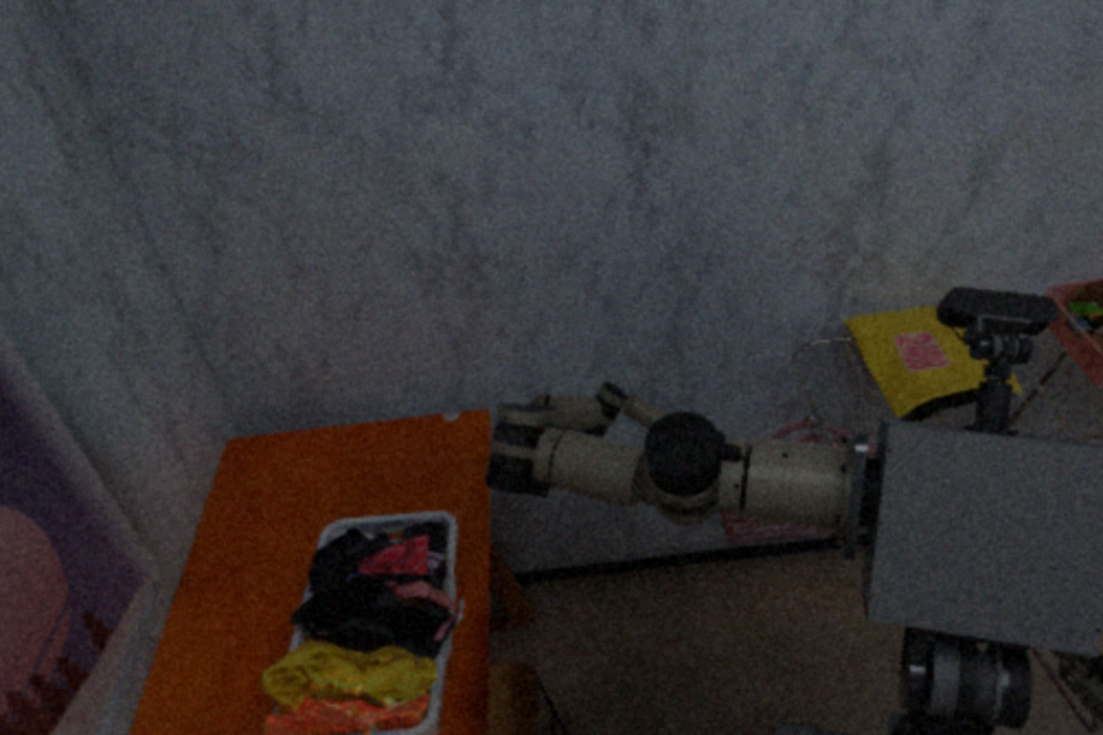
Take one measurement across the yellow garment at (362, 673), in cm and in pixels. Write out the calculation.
True size ≈ 25.2 cm
Edge pixels: (260, 680), (436, 668)
Apparent size = √((436 − 260)² + (680 − 668)²) = 176 px
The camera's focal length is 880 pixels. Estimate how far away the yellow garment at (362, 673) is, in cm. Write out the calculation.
Distance = focal length × true size ÷ apparent size = 880 × 25.2 ÷ 176 = 126.0 cm
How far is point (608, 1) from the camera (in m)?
1.54
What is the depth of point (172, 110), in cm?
159.4
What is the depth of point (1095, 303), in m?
1.84
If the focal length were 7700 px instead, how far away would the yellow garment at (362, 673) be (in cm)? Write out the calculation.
Distance = focal length × true size ÷ apparent size = 7700 × 25.2 ÷ 176 = 1102.5 cm
